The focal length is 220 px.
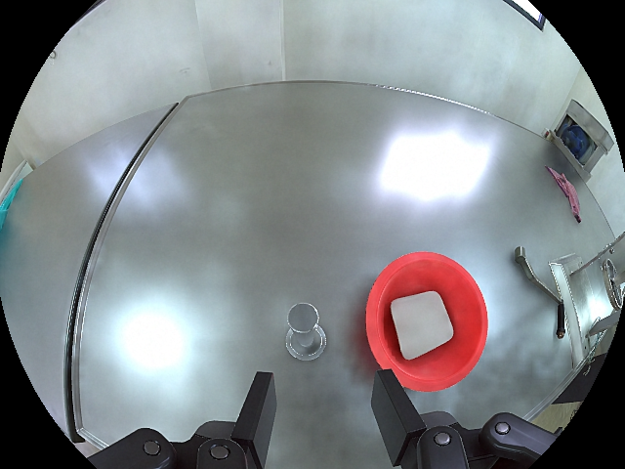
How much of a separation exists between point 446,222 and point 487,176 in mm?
279

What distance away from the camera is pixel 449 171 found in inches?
17.46

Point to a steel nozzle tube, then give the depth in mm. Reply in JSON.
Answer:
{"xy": [315, 343], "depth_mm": 242}

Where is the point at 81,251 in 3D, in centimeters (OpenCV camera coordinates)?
(-53.7, 4.0, 30.5)

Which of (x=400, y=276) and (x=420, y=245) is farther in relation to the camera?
(x=420, y=245)

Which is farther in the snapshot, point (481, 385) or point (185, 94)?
point (185, 94)

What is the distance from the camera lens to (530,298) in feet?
0.883

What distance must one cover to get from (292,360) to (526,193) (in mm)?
758

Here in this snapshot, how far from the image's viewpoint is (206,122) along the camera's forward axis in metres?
0.544

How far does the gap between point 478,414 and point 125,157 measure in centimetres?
101.8

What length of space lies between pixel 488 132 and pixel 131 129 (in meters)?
1.430

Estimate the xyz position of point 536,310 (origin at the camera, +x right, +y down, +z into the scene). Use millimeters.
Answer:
(449, 152, 255)

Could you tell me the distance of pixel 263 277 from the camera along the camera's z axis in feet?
0.988

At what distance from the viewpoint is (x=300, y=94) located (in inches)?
25.16

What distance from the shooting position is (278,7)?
0.702m

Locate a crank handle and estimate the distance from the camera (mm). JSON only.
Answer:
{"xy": [543, 287], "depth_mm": 263}

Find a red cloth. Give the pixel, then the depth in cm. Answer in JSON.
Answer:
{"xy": [551, 172], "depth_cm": 52.4}

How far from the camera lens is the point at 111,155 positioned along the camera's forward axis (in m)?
0.498

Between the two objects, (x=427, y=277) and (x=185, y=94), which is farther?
(x=185, y=94)

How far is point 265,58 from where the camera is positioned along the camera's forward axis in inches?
38.10
